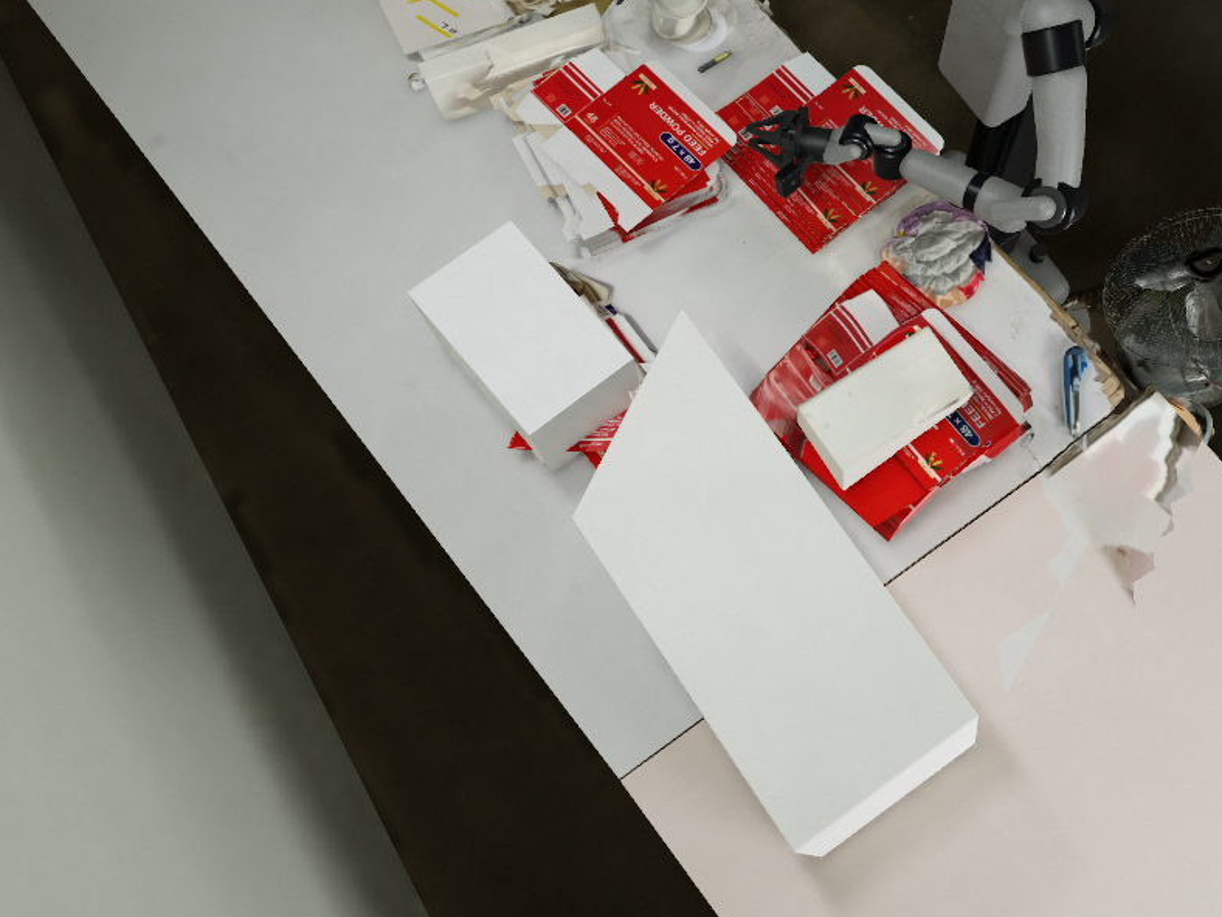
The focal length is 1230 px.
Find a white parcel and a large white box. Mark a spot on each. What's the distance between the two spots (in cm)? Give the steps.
White parcel: pixel (563, 371), depth ~ 189.6 cm
Large white box: pixel (678, 500), depth ~ 170.5 cm
Difference in the image plane ~ 27.8 cm
Depth difference = 189.6 - 170.5 = 19.1 cm
Straight-line distance = sqrt(difference in the image plane**2 + depth difference**2) = sqrt(27.8**2 + 19.1**2) = 33.7 cm
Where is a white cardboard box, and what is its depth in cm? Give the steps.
Position in the image: (912, 368)
Opposite edges: (815, 451), (951, 360)
Size in pixels = sqrt((951 - 815)**2 + (451 - 360)**2) = 164 px
Actual size ~ 25.2 cm
Distance = focal length * actual size / size in pixels = 1230 * 25.2 / 164 = 189.0 cm
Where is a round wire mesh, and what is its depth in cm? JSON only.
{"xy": [1215, 321], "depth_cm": 267.7}
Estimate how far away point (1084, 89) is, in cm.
178.5
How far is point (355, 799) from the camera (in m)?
2.625
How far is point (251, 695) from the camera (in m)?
2.340
